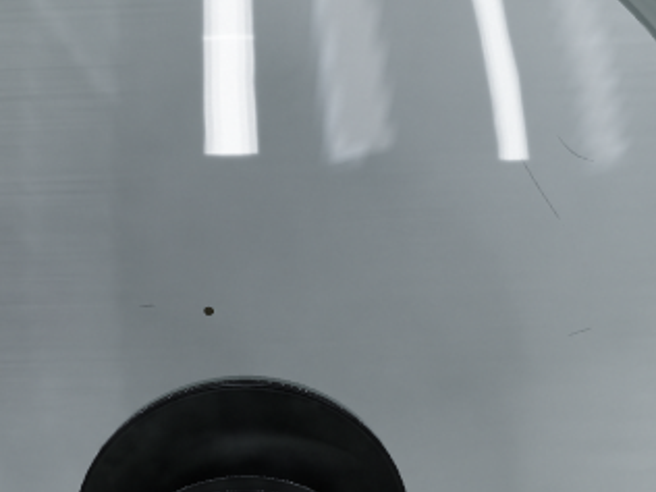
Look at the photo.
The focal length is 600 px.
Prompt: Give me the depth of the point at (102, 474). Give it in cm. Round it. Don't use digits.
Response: Ten centimetres

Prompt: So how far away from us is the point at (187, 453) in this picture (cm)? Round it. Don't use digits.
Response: Ten centimetres

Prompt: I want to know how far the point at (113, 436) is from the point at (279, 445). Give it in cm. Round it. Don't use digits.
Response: Three centimetres

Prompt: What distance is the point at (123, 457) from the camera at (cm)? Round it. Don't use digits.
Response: Ten centimetres

